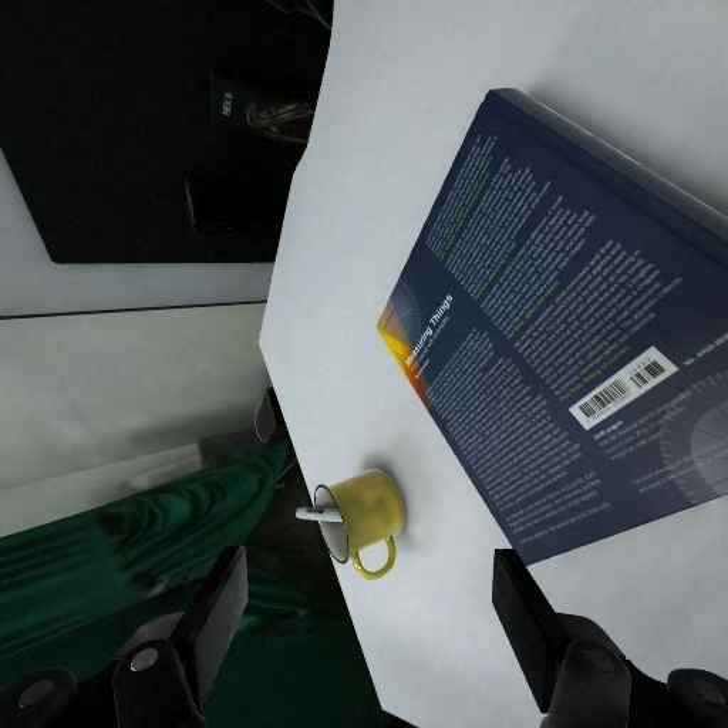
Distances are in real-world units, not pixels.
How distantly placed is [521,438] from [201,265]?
3.755ft

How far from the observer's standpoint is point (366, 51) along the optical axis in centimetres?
37.8

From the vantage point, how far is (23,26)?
555 mm

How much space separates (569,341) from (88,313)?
4.487 feet

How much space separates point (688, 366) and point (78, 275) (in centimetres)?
128.7

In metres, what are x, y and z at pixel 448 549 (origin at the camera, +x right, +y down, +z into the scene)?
(0.093, 0.204, 0.389)

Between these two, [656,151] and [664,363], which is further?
[656,151]

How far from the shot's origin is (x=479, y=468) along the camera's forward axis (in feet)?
0.882

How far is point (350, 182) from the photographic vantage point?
0.443 meters

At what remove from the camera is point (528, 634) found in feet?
0.314

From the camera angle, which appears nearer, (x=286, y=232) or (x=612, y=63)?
(x=612, y=63)

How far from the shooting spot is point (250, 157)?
870mm

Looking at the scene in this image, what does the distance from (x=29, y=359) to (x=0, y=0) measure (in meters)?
1.084

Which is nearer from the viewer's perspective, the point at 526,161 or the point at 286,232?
the point at 526,161

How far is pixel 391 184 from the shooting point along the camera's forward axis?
0.376 m

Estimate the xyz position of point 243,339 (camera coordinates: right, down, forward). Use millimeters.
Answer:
(-550, -114, 1626)

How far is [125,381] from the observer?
1586 millimetres
